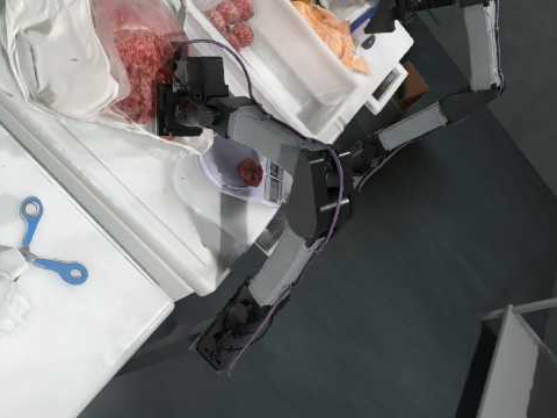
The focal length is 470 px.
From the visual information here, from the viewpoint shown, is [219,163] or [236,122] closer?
[236,122]

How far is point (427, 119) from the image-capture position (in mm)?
1140

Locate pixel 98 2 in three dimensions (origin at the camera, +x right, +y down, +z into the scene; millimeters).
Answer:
(-317, -364, 854)

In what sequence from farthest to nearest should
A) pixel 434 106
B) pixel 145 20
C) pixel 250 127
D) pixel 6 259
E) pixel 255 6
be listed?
pixel 255 6, pixel 434 106, pixel 145 20, pixel 6 259, pixel 250 127

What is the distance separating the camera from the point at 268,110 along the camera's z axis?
116.5 cm

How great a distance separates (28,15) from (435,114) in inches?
33.67

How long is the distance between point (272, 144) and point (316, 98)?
70.6cm

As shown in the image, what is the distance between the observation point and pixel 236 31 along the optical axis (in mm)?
1245

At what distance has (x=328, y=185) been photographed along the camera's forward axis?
2.450 ft

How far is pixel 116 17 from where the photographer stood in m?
0.983

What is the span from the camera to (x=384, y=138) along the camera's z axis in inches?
48.58

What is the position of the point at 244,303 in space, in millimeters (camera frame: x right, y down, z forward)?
(-62, 172, 861)

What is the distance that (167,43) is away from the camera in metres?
1.001

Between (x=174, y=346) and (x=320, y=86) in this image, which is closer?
(x=174, y=346)

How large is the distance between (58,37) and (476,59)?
83.0 cm

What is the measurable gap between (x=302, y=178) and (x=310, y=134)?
1.518 feet

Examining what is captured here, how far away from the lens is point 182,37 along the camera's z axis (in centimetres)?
103.2
